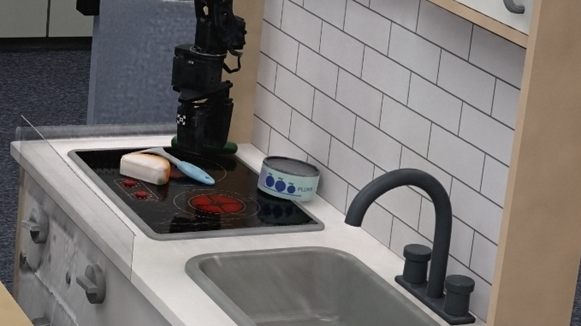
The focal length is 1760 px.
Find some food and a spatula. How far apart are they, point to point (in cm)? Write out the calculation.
Food: pixel (153, 168), depth ≈ 189.7 cm
Spatula: pixel (158, 151), depth ≈ 196.3 cm
Difference in the image plane ≈ 2.1 cm
Depth difference = 196.3 - 189.7 = 6.6 cm
Total distance = √(difference in the image plane² + depth difference²) = √(2.1² + 6.6²) = 6.9 cm
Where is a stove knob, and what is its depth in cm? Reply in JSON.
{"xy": [97, 294], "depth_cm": 177.2}
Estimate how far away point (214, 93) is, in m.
1.889
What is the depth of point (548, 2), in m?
1.392
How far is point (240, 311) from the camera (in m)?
1.583
